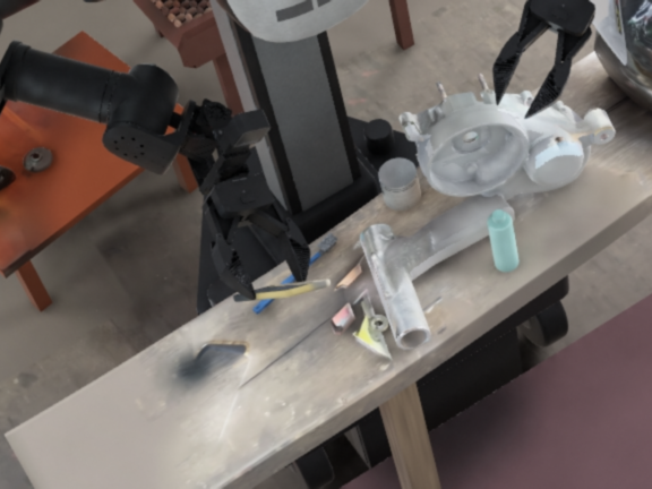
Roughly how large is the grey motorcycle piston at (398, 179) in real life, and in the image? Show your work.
True size ≈ 7.9 cm
Edge pixels: (394, 158), (405, 209)
Size in the image = sqrt((405 - 394)^2 + (209 - 158)^2) = 52 px
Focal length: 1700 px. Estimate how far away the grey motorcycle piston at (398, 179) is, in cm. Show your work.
Distance from the camera = focal length * true size / size in the image = 1700 * 7.9 / 52 = 258.3 cm
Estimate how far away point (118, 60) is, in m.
3.529
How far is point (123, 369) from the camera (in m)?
2.490
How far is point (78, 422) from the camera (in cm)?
244.6
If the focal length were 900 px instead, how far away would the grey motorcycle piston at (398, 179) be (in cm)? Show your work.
Distance from the camera = focal length * true size / size in the image = 900 * 7.9 / 52 = 136.7 cm
